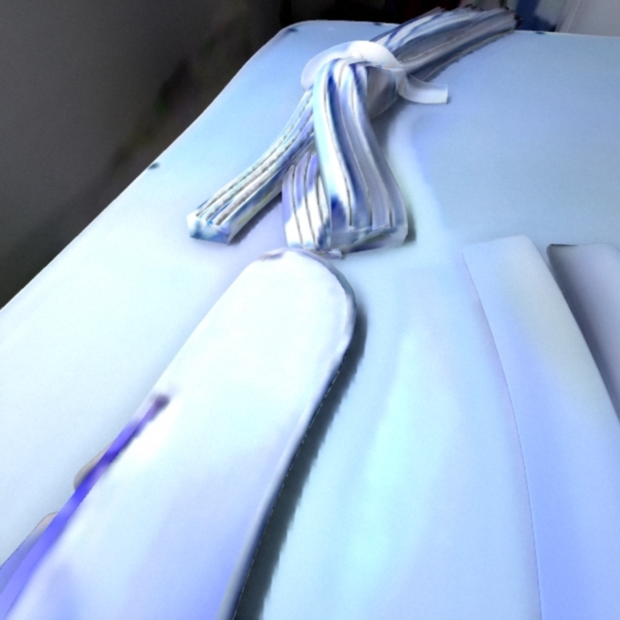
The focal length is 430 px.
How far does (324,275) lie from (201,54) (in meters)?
1.117

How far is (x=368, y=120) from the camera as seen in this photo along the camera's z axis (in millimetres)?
275

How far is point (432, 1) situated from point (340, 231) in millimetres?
1167

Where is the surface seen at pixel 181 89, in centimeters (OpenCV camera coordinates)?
(-30.9, -53.1, 102.9)

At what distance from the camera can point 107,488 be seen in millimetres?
135

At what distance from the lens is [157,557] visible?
0.402ft

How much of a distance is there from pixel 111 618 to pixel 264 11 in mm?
1656

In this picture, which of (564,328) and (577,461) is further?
(564,328)

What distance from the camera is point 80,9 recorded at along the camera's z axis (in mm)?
712

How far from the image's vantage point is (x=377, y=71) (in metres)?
0.313

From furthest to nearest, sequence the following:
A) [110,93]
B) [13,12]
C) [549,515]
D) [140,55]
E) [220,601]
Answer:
[140,55]
[110,93]
[13,12]
[549,515]
[220,601]

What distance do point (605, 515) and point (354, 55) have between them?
0.340 m

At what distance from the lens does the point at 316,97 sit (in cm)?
27.9

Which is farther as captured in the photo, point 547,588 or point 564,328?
point 564,328

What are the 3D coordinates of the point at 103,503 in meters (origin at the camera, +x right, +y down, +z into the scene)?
(-0.064, 0.060, 0.132)

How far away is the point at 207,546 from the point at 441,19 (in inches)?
19.68

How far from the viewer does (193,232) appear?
24.1 centimetres

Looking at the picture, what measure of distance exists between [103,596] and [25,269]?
73.5cm

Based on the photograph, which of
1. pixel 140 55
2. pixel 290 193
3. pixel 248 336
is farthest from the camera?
pixel 140 55

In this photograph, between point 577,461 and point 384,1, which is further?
point 384,1

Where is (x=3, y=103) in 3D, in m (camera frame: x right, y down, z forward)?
(-0.443, -0.299, 0.617)

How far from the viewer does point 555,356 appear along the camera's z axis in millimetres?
176

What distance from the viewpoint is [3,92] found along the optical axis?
2.013ft
